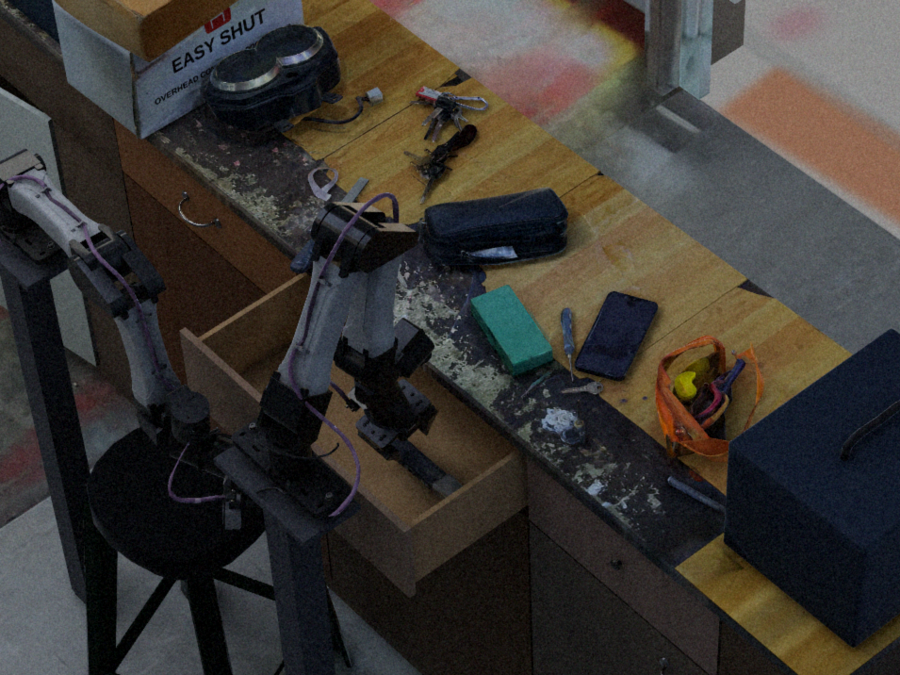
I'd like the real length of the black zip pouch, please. 0.22 metres
